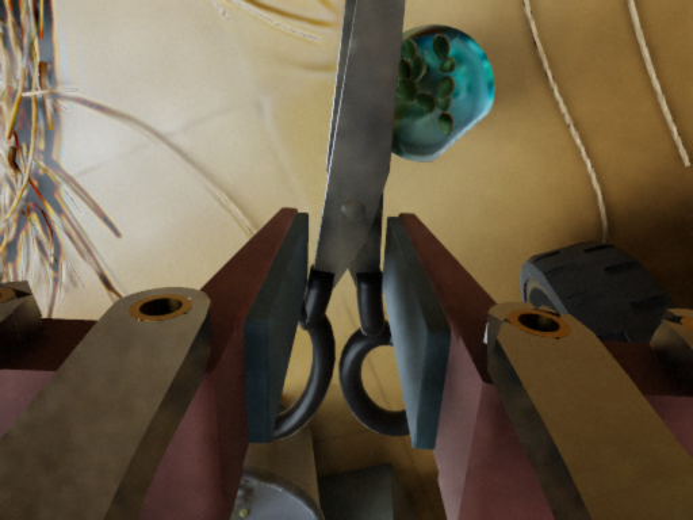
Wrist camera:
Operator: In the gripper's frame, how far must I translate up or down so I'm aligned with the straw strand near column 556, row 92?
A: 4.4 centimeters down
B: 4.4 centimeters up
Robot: B: 4.4 centimeters up
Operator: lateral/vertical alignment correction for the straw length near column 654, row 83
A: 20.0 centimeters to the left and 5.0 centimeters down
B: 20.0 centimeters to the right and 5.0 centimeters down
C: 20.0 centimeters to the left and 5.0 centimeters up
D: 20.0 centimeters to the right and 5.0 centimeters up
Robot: D: 20.0 centimeters to the right and 5.0 centimeters up
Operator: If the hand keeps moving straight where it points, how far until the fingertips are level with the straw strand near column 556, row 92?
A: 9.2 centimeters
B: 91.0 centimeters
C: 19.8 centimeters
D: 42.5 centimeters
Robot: C: 19.8 centimeters
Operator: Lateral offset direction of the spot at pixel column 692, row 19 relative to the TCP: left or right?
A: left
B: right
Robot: B: right
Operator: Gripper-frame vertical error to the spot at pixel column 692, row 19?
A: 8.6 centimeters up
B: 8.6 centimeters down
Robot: A: 8.6 centimeters up
